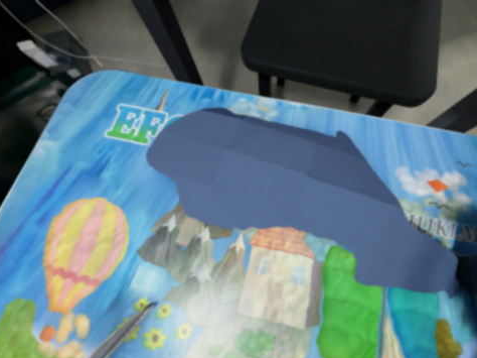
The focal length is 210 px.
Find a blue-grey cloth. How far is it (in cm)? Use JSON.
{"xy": [221, 192], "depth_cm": 20.1}
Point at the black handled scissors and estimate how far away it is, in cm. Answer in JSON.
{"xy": [108, 349], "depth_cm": 17.7}
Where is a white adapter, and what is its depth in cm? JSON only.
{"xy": [35, 51], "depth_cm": 74.0}
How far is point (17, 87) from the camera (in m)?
0.854
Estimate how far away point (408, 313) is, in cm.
19.3
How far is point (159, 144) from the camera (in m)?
0.222
